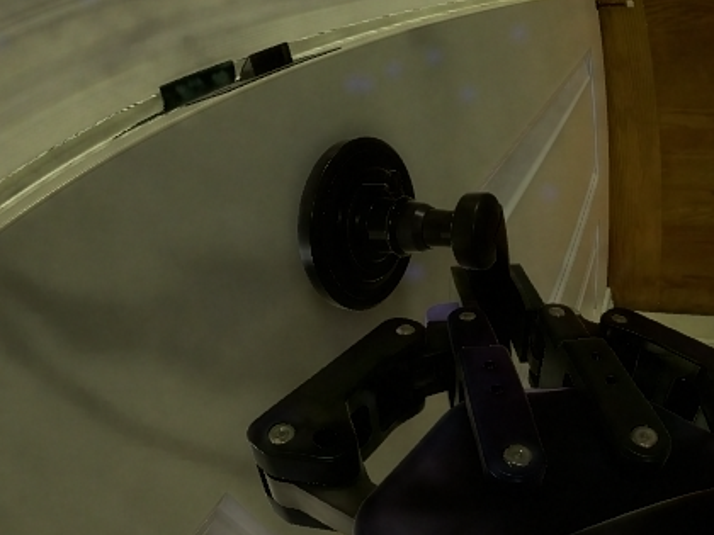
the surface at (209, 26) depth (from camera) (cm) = 15.3
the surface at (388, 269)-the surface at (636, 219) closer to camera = surface at (388, 269)
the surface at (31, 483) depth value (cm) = 7.5
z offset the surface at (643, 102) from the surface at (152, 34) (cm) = 63.3
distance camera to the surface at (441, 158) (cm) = 21.1
